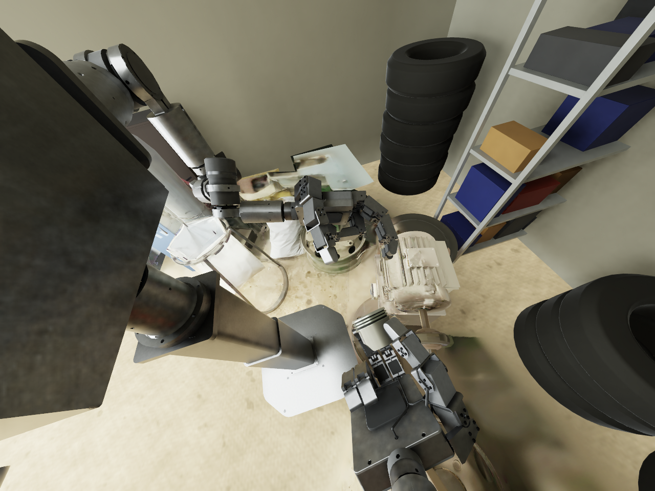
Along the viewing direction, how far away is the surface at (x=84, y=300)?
From the viewpoint of this photo, the surface at (x=84, y=300) is 189 millimetres away.
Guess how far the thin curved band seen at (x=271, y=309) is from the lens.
The camera sees the thin curved band seen at (x=271, y=309) at a depth of 1863 millimetres.
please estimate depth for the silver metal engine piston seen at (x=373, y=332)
In this image, the depth of the silver metal engine piston seen at (x=373, y=332) is roughly 322 millimetres.
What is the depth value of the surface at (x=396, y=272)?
The depth at the surface at (x=396, y=272) is 535 millimetres.
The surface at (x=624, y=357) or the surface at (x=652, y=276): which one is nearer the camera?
In this photo, of the surface at (x=624, y=357) and the surface at (x=652, y=276), the one closer to the camera is the surface at (x=624, y=357).
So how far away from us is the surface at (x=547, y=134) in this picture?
The camera's distance to the surface at (x=547, y=134) comes out to 1273 millimetres.
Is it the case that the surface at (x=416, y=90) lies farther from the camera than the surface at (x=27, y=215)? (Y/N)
Y
